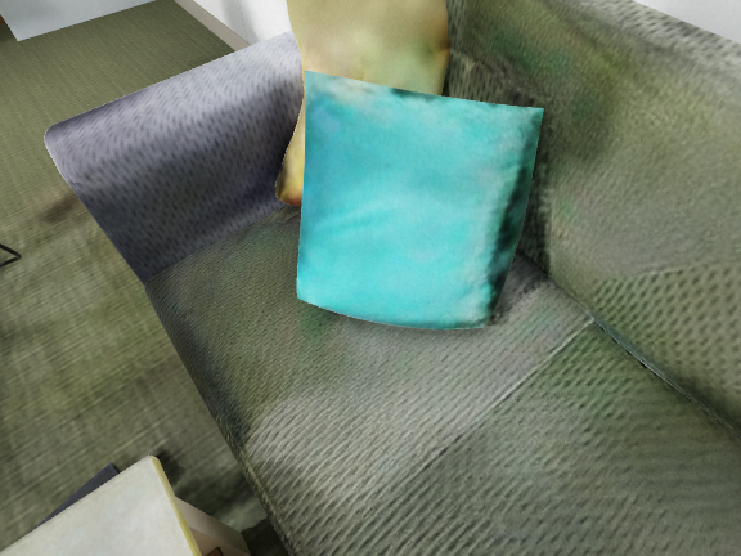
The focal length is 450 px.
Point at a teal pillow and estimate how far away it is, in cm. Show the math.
Location: (390, 161)
Edges: (386, 324), (423, 92)
Size in the image = √((423 - 386)² + (324 - 92)²) = 235 px
Real size ≈ 29.3 cm
Distance from the camera = focal length × real size / size in the image = 450 × 29.3 / 235 = 56.1 cm
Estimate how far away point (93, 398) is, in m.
1.049
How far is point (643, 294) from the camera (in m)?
0.570
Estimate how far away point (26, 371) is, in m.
1.097
